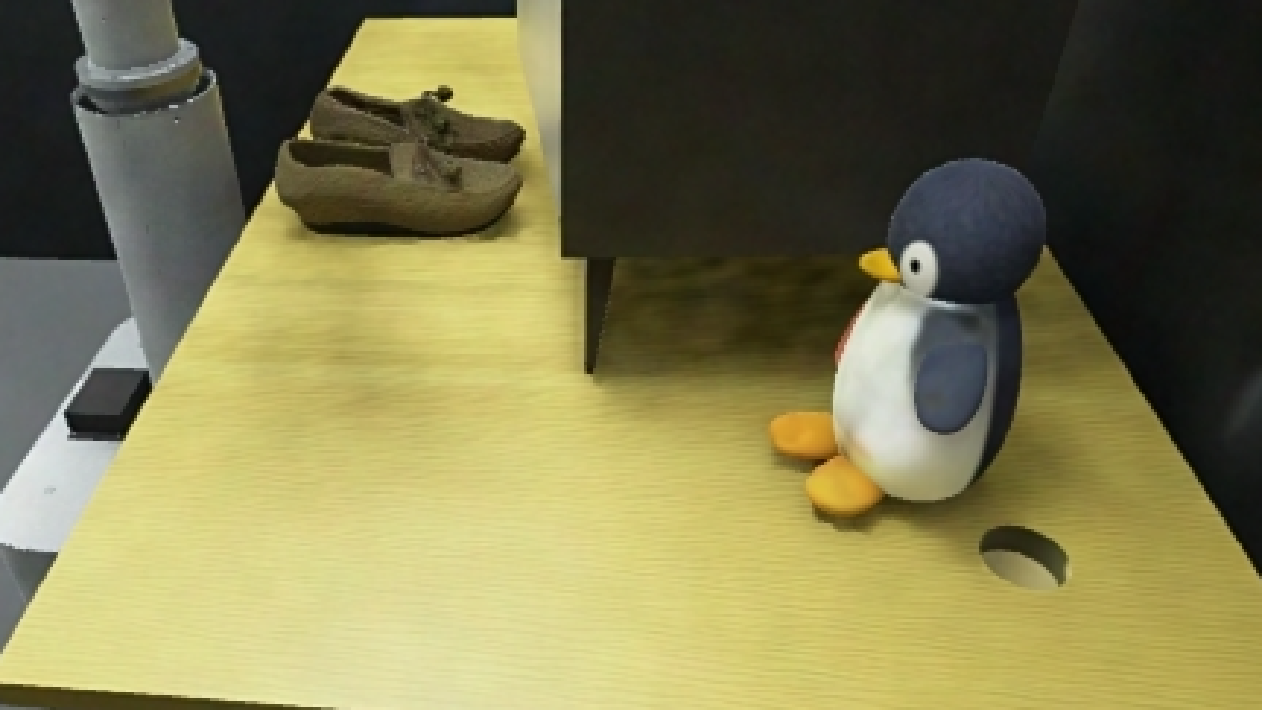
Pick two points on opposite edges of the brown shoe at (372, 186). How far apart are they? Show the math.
Real size ≈ 24.5 cm
Opposite edges: (275, 186), (522, 186)
Size in pixels = 522 - 275 = 247 px
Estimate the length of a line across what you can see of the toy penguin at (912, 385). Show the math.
Real size ≈ 24.0 cm
Opposite edges: (842, 516), (1026, 178)
Size in pixels = √((1026 - 842)² + (516 - 178)²) = 385 px
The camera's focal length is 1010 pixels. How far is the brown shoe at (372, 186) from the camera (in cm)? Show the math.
Depth = focal length × real size / size in pixels = 1010 × 24.5 / 247 = 100.2 cm
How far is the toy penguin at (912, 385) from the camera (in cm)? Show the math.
Depth = focal length × real size / size in pixels = 1010 × 24.0 / 385 = 63.0 cm
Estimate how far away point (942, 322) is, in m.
0.62
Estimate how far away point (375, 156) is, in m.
1.04
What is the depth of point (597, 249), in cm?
74.6
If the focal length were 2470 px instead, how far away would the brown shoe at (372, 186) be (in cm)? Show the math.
Depth = focal length × real size / size in pixels = 2470 × 24.5 / 247 = 245.0 cm
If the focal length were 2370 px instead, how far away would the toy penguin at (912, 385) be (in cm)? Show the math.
Depth = focal length × real size / size in pixels = 2370 × 24.0 / 385 = 147.7 cm
